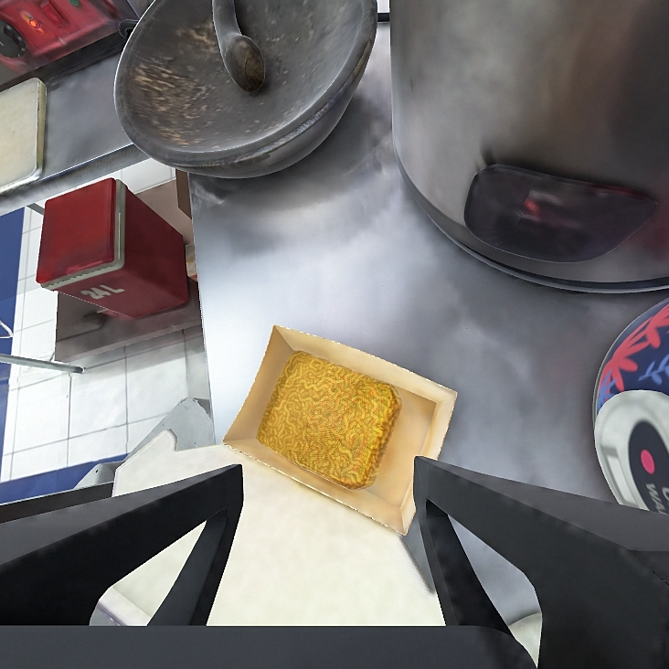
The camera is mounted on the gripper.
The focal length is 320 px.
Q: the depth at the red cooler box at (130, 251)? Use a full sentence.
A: The camera sees the red cooler box at (130, 251) at a depth of 40.1 inches.
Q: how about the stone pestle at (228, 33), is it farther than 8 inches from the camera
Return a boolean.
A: True
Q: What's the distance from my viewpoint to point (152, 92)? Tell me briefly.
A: In camera coordinates, point (152, 92) has a depth of 17.5 inches.
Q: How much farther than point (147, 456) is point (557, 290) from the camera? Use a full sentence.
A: The additional distance from the camera to point (557, 290), beyond point (147, 456), is 1.7 inches.
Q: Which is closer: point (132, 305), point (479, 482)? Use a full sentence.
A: Of point (132, 305) and point (479, 482), the one in front from the camera's view is point (479, 482).
